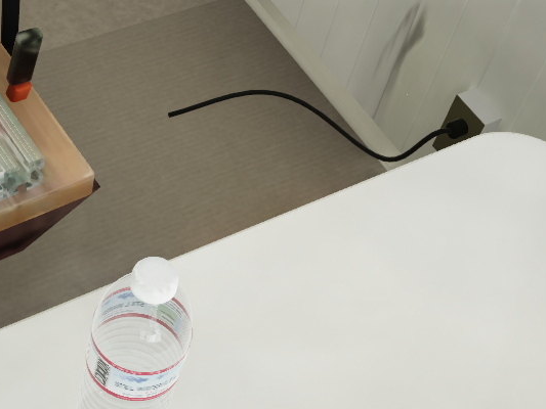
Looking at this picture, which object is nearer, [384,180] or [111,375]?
[111,375]

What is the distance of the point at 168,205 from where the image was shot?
6.376 ft

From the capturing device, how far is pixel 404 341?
952 millimetres

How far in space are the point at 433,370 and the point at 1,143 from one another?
40.6 centimetres

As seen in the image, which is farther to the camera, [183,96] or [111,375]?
[183,96]

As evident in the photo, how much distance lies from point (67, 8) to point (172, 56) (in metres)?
0.218

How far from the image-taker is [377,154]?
6.624ft

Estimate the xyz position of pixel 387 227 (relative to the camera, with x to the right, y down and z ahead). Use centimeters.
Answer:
(10.0, 2.0, 102.3)

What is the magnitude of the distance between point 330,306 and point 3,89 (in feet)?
1.215

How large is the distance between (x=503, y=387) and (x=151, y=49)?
135.2 centimetres

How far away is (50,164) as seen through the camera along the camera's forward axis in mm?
1043

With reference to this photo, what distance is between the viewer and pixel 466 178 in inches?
42.50

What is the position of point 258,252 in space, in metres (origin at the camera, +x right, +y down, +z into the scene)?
(-0.012, 0.039, 0.977)

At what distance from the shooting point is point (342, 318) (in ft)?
3.127

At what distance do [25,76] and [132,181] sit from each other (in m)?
0.912

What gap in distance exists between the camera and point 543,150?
112.3cm

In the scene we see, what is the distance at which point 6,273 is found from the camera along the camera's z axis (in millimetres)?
1796

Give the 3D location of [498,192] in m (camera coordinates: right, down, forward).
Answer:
(0.206, -0.011, 1.077)

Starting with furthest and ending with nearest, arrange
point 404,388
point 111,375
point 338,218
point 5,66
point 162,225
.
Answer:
point 162,225
point 5,66
point 338,218
point 404,388
point 111,375

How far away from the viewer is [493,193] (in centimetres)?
107.5

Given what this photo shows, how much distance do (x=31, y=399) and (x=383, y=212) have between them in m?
0.353

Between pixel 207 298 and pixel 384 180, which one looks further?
pixel 384 180

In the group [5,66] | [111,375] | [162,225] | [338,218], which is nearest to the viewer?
[111,375]
